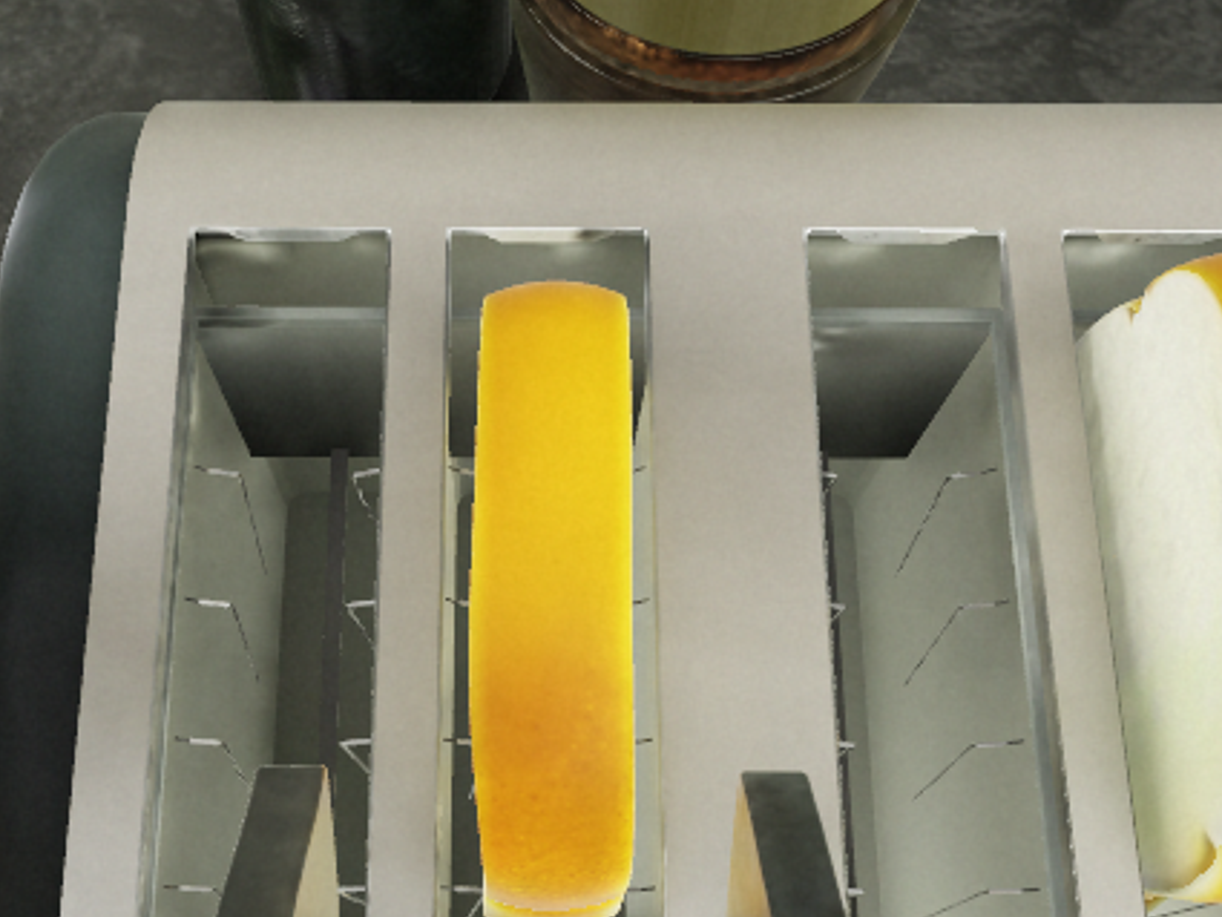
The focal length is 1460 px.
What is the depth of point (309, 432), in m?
0.335
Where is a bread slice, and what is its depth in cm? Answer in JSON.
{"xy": [547, 461], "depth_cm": 19.3}
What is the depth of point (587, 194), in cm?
27.2
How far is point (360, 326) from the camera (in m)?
0.281
